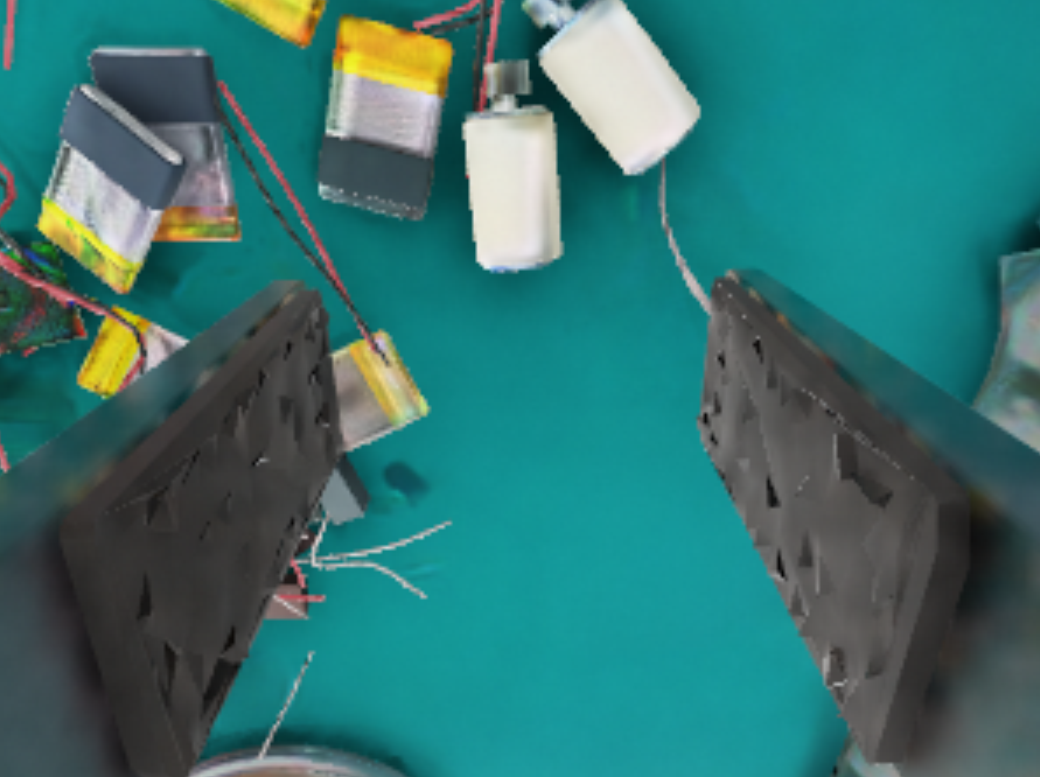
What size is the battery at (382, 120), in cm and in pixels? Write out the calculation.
Real size ≈ 3.1 cm
Opposite edges: (368, 209), (397, 28)
Size in pixels = √((397 − 368)² + (209 − 28)²) = 183 px
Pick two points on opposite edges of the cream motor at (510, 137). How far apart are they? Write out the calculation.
Real size ≈ 3.3 cm
Opposite edges: (506, 63), (518, 269)
Size in pixels = √((518 − 506)² + (269 − 63)²) = 206 px
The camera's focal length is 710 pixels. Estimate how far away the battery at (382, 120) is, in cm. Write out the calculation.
Distance = focal length × real size ÷ size in pixels = 710 × 3.1 ÷ 183 = 12.0 cm
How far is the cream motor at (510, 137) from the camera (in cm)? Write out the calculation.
Distance = focal length × real size ÷ size in pixels = 710 × 3.3 ÷ 206 = 11.4 cm
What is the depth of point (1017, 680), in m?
0.04
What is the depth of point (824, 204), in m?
0.14
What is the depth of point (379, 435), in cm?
15.1
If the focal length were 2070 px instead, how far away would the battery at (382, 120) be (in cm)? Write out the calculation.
Distance = focal length × real size ÷ size in pixels = 2070 × 3.1 ÷ 183 = 35.1 cm
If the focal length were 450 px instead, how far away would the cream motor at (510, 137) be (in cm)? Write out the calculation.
Distance = focal length × real size ÷ size in pixels = 450 × 3.3 ÷ 206 = 7.2 cm
